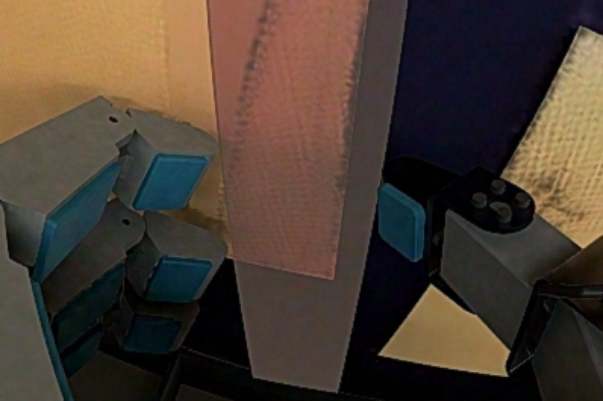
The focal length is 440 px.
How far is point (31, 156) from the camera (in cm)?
8.5
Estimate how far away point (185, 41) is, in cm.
13.8
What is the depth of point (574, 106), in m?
0.127
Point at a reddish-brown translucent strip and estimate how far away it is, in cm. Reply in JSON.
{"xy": [300, 11], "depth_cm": 11.1}
